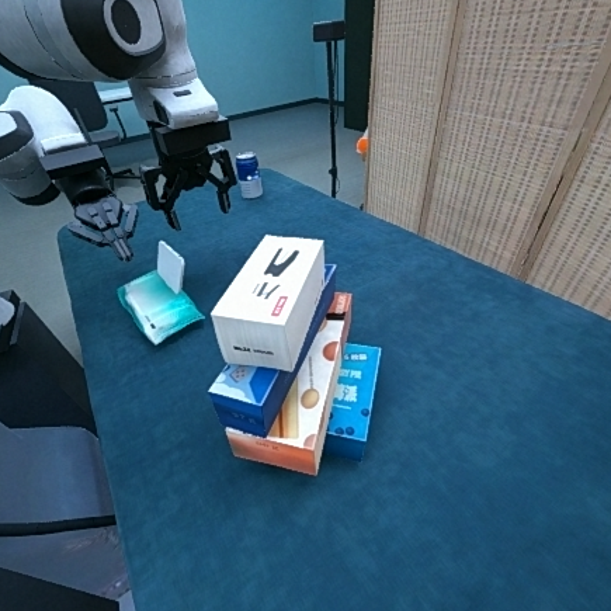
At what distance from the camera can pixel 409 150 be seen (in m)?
1.40

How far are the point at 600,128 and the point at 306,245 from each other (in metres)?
0.90

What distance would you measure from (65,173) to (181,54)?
0.30 metres

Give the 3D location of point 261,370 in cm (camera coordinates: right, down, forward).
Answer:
(-3.9, 5.8, 27.5)

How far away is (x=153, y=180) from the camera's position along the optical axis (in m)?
0.48

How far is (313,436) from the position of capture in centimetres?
27.9

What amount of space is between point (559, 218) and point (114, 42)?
1069mm

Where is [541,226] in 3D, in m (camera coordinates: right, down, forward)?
(0.691, -0.223, 0.967)

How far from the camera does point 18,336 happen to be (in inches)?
22.81

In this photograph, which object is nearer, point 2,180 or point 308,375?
point 308,375

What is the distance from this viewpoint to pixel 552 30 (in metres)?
0.83

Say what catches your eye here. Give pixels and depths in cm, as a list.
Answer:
- long blue cracker box (243, 398): 25.3 cm
- teal wet wipes pack (169, 302): 55.1 cm
- blue cookie box (361, 384): 38.0 cm
- white box (283, 305): 25.2 cm

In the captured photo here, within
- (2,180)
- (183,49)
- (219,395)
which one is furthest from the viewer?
(2,180)

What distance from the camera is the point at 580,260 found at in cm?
87.8

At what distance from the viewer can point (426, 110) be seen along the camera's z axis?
1.26 metres

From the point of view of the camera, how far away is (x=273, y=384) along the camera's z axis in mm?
263

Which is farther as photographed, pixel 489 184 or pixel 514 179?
pixel 489 184

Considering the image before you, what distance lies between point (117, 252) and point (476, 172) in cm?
112.3
